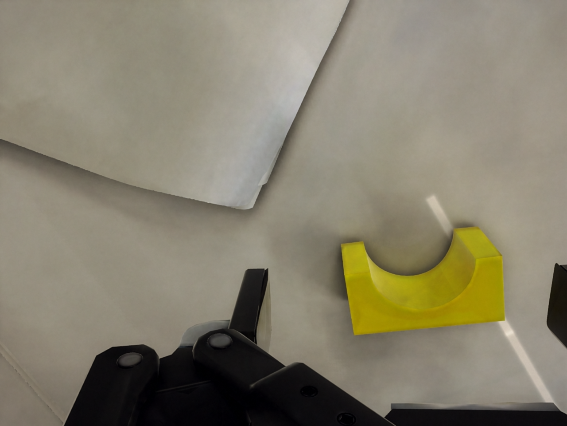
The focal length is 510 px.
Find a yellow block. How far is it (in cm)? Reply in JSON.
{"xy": [444, 296], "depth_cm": 20.7}
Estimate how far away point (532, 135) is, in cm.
21.2
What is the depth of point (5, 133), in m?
0.21
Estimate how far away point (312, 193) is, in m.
0.23
